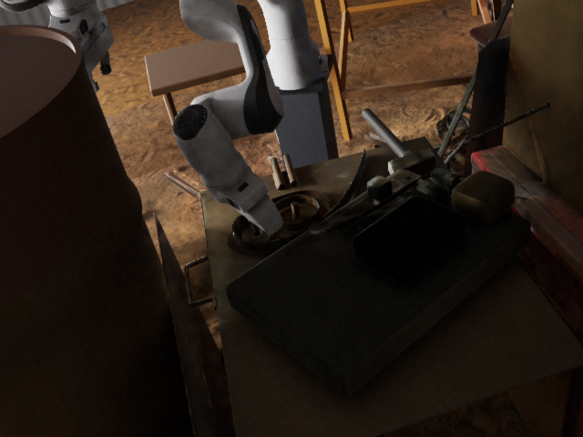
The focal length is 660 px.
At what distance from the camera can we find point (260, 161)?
2.34 m

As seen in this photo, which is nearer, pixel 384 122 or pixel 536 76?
pixel 536 76

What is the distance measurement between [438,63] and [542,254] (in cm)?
162.3

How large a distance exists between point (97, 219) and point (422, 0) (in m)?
2.28

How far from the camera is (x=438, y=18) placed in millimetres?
2911

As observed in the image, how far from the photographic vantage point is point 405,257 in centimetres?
102.7

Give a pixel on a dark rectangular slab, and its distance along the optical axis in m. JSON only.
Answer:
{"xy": [380, 304], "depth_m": 1.024}

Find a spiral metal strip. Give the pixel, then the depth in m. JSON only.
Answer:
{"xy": [278, 200], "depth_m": 1.418}

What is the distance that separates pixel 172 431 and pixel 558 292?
72.2 centimetres

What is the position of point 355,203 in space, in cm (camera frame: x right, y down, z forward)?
(12.1, -2.8, 124.9)

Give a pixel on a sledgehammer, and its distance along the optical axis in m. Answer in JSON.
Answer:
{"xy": [424, 157], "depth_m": 1.408}

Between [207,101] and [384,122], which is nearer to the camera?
[207,101]

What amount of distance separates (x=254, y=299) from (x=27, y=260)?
0.38 metres

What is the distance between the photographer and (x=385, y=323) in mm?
990

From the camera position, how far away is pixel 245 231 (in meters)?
1.36

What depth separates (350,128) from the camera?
2.31 metres

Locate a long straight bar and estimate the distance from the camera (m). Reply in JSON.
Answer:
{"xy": [457, 118], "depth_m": 1.828}

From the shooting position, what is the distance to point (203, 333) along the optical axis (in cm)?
144.8

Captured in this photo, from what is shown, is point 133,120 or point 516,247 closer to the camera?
point 516,247

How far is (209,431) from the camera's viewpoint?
3.424 feet

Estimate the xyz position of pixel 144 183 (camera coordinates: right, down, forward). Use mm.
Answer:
(-531, -127, 2389)
